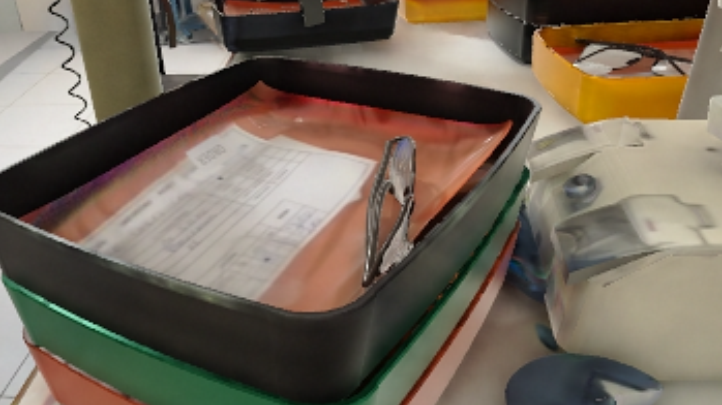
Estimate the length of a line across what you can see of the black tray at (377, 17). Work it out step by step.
Actual span ≈ 22.2 cm
Opposite edges: (215, 22), (399, 6)
Span in pixels = √((399 - 215)² + (22 - 6)²) = 185 px
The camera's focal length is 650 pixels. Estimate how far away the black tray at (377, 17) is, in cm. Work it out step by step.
Distance from the camera = focal length · actual span / span in pixels = 650 · 22.2 / 185 = 78.0 cm
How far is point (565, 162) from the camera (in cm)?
38.5
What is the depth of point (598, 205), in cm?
34.3
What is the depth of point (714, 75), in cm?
43.5
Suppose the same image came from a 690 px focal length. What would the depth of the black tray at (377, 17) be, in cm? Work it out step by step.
Distance from the camera = focal length · actual span / span in pixels = 690 · 22.2 / 185 = 82.8 cm
